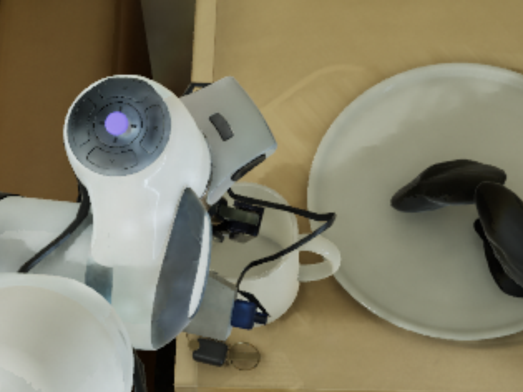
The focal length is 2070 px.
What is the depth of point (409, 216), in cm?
178.5
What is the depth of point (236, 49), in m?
1.86
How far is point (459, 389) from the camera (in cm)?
172.7
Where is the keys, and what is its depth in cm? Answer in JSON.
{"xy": [205, 351], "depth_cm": 173.4}
